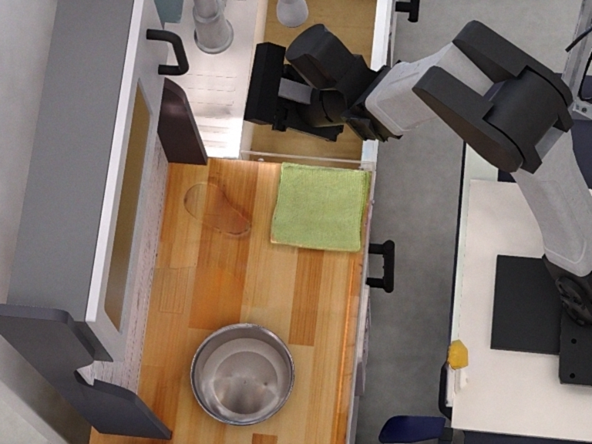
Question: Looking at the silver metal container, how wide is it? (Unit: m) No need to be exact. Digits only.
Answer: 0.1

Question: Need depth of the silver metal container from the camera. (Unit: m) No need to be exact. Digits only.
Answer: 1.8

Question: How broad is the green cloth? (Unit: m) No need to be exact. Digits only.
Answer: 0.1

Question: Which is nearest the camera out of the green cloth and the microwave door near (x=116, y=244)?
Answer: microwave door

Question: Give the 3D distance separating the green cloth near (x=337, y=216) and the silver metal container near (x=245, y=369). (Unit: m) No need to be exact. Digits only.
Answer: 0.2

